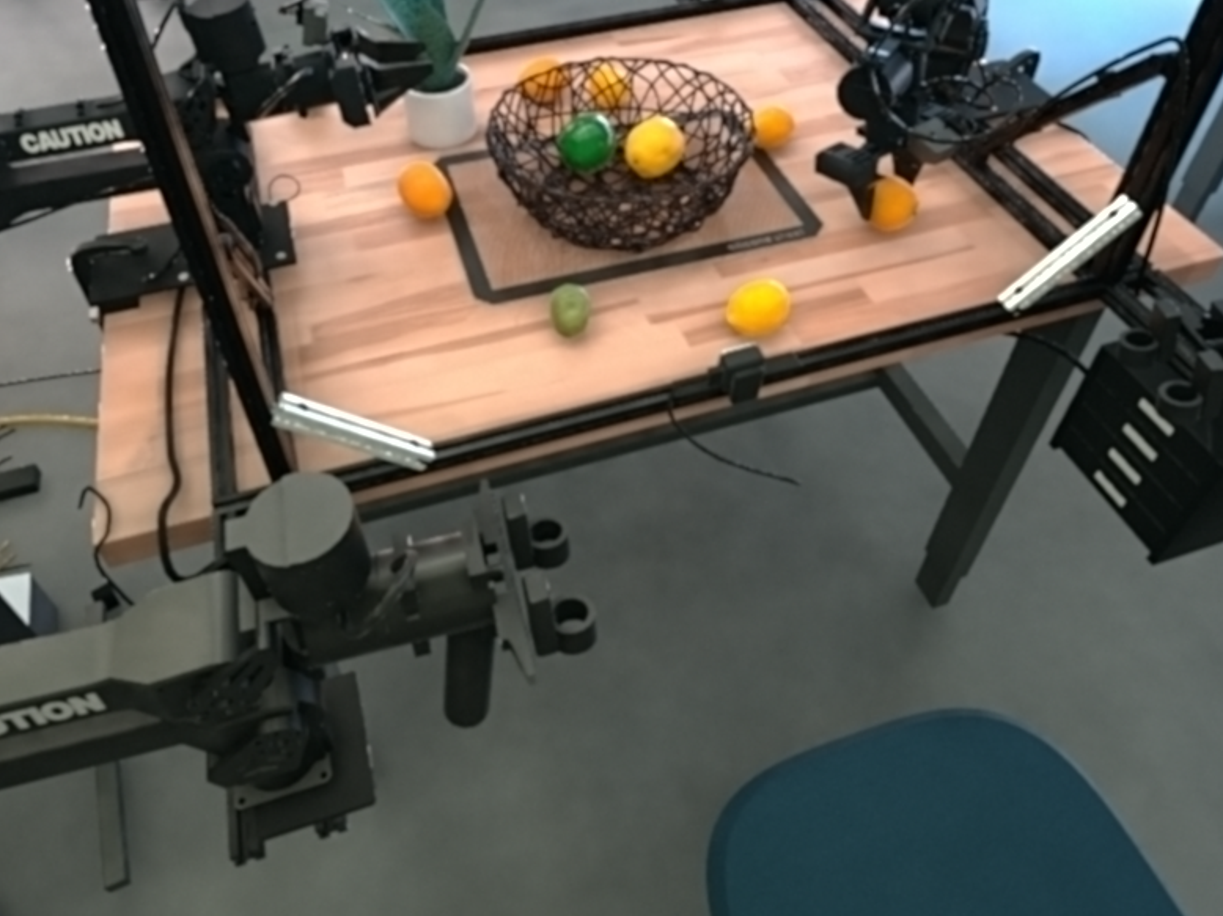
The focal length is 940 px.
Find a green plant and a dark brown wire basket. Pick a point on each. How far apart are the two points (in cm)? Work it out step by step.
Green plant: pixel (451, 85), depth: about 122.5 cm
Dark brown wire basket: pixel (539, 216), depth: about 104.5 cm
Gap across the image: about 22.8 cm
Depth gap = 122.5 - 104.5 = 18.0 cm
Straight-line distance = sqrt(gap across the image^2 + depth gap^2) = sqrt(22.8^2 + 18.0^2) = 29.0 cm
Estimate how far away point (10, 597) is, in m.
1.579
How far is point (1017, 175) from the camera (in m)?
1.183
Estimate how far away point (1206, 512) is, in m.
0.921
